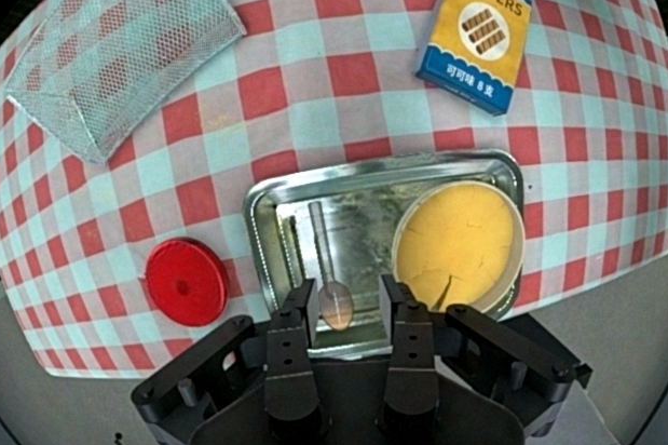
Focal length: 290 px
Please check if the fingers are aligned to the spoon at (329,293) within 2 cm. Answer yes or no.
No.
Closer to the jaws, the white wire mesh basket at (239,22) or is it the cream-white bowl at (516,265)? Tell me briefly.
I'd say the cream-white bowl.
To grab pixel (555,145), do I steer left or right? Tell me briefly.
Right, no doubt.
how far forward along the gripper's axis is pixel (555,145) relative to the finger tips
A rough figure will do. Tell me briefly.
Roughly 13 cm.
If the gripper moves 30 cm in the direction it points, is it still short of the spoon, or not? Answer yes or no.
No.
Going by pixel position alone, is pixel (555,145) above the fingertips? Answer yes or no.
Yes.
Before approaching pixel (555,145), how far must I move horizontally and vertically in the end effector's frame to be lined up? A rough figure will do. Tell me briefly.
Go 23 cm right and 11 cm up.
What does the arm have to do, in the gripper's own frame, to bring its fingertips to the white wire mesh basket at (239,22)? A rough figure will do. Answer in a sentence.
It's 9 cm left, 20 cm up and 9 cm forward in the gripper's frame.
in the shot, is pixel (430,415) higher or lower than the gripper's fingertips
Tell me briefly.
Pixel (430,415) is lower in the shot.
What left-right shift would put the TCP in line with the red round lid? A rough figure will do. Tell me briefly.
Should be 15 cm left.
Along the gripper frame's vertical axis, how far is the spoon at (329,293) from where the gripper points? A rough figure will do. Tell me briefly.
Move 5 cm down.
